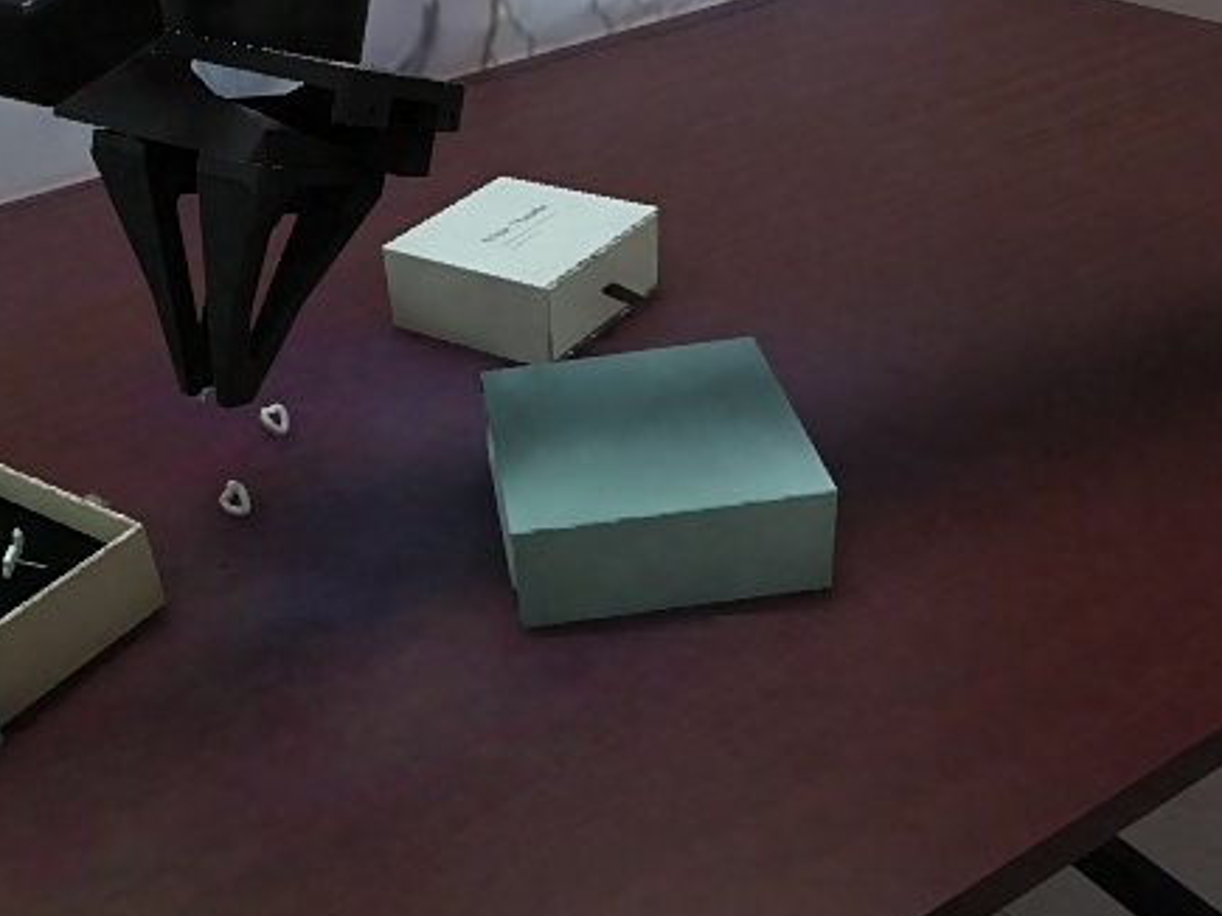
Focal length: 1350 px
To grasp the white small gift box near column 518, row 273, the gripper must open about 4.2 inches.
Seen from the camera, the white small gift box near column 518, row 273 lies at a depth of 19.9 inches.
